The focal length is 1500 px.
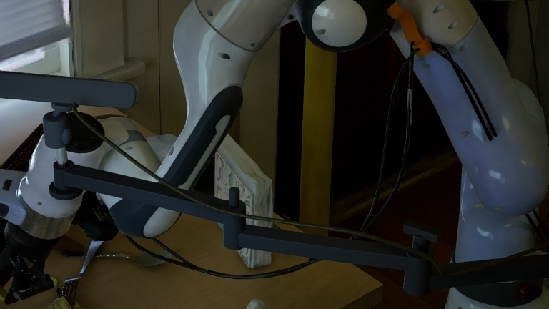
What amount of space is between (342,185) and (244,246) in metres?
2.235

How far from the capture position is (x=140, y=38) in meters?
3.187

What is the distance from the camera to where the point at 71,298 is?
95.53 inches

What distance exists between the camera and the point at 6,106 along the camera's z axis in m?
2.934

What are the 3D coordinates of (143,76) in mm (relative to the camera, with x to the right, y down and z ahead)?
(-283, -167, 3241)

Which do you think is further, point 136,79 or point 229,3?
point 136,79

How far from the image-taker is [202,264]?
2511mm

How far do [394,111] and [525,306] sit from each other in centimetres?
183.3

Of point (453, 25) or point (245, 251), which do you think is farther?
point (245, 251)

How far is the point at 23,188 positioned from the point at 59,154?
313mm

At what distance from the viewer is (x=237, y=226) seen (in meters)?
1.670

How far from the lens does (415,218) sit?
394.2 centimetres

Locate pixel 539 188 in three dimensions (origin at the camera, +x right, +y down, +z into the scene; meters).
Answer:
(0.342, 0.044, 1.943)

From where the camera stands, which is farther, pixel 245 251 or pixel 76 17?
pixel 76 17

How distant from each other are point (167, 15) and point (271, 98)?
16.48 inches

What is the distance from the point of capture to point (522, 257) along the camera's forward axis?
1.669 m

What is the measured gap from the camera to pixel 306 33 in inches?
73.63
